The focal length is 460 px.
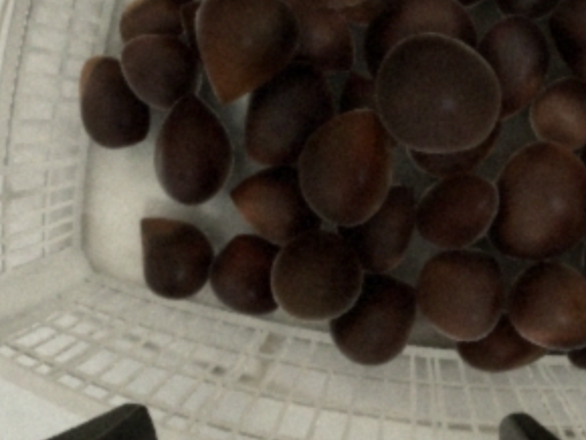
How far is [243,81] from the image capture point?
8.00 inches

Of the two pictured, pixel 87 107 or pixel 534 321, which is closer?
pixel 534 321

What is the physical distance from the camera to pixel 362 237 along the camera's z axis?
23.5cm

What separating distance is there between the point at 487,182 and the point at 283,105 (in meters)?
0.11

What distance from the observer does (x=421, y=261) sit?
10.76 inches

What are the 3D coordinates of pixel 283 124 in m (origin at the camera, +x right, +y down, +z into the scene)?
(-0.005, -0.047, 0.223)

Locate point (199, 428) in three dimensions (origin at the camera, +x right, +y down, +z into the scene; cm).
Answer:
(-4.4, 9.4, 18.9)

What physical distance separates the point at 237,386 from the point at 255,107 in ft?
0.47

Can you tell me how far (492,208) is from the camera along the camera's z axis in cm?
20.4

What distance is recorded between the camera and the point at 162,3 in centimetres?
24.9

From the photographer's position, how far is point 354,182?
199mm

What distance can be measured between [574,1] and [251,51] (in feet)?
0.54

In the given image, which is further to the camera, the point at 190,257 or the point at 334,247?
the point at 190,257

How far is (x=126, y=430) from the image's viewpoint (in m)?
0.09

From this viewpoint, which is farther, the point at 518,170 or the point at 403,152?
the point at 403,152

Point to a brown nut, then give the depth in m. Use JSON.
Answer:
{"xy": [247, 23], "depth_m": 0.186}

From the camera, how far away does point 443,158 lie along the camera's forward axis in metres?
0.22

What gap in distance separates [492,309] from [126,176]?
246 mm
